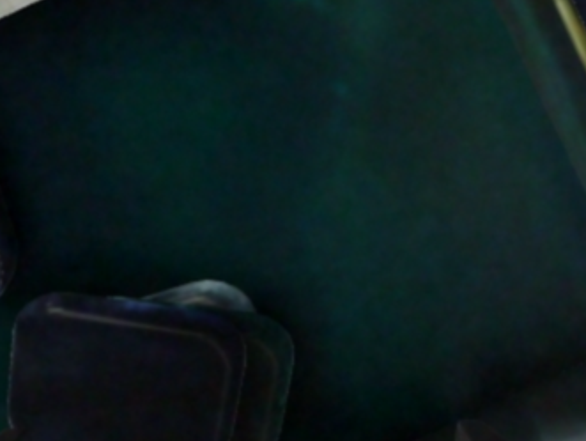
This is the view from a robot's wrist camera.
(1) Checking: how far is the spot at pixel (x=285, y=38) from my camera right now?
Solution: approx. 6.7 inches
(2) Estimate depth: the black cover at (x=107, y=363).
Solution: approx. 7.2 inches
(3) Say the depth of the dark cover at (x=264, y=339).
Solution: approx. 7.4 inches
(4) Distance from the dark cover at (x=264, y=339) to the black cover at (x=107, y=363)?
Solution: approx. 1.2 inches
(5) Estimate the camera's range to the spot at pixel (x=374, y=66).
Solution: approx. 6.8 inches
